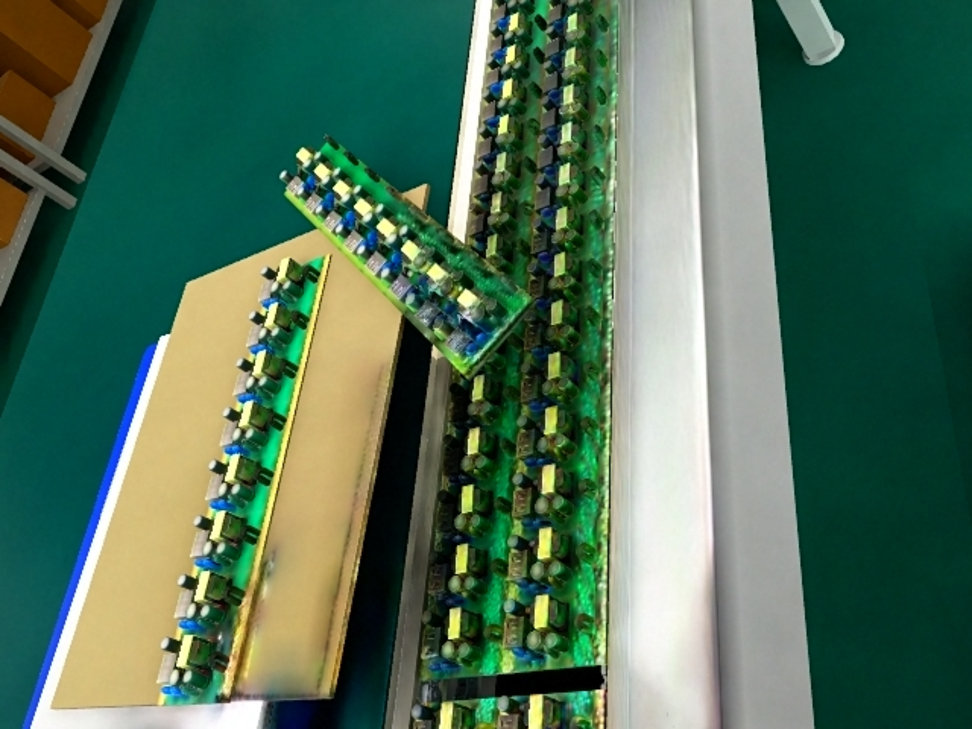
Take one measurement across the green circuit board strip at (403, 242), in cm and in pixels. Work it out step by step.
Real size ≈ 4.6 cm
Endpoints: (370, 282), (428, 215)
Size in pixels = √((428 - 370)² + (282 - 215)²) = 89 px
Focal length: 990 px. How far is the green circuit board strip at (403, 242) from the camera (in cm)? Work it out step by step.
Distance from the camera = focal length × real size / size in pixels = 990 × 4.6 / 89 = 51.2 cm
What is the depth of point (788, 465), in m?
0.498
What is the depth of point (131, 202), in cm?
89.1
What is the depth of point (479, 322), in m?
0.435
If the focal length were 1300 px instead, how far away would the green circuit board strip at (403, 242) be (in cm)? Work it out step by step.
Distance from the camera = focal length × real size / size in pixels = 1300 × 4.6 / 89 = 67.2 cm
